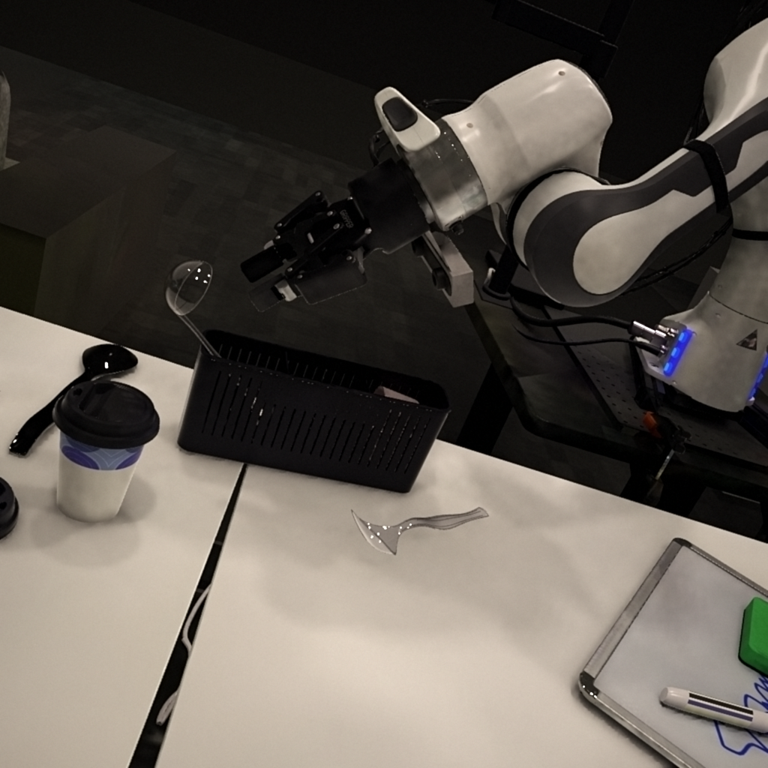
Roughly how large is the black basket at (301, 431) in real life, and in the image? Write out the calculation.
True size ≈ 25.3 cm
Edge pixels: (189, 387), (432, 445)
Size in pixels = √((432 − 189)² + (445 − 387)²) = 250 px
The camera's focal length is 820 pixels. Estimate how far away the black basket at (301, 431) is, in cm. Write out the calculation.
Depth = focal length × true size ÷ size in pixels = 820 × 25.3 ÷ 250 = 83.0 cm
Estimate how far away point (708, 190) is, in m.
0.69
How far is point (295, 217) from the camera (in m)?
0.79
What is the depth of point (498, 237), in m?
1.90
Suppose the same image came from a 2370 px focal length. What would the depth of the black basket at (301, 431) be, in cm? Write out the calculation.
Depth = focal length × true size ÷ size in pixels = 2370 × 25.3 ÷ 250 = 239.8 cm
